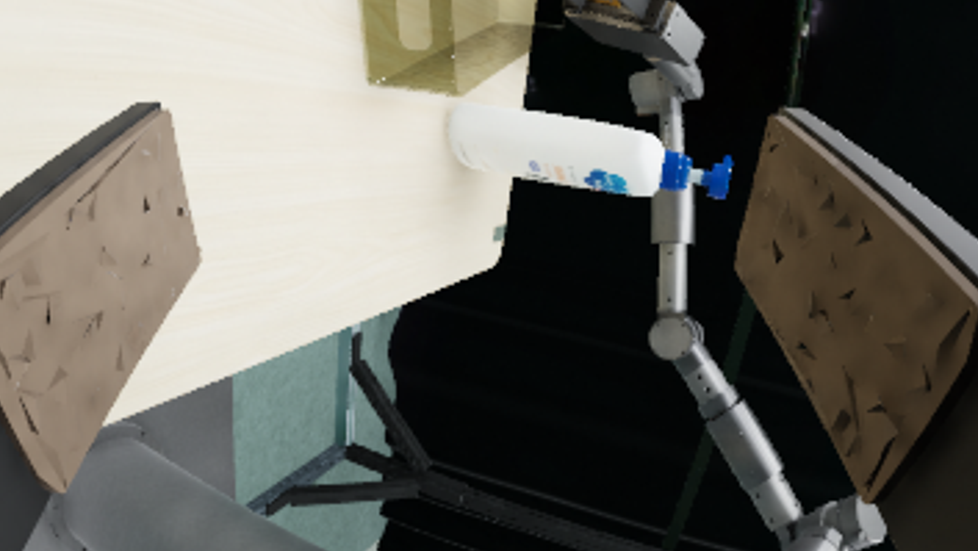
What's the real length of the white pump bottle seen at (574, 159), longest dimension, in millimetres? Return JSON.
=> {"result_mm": 202}
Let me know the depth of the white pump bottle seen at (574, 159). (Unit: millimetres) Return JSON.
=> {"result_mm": 539}
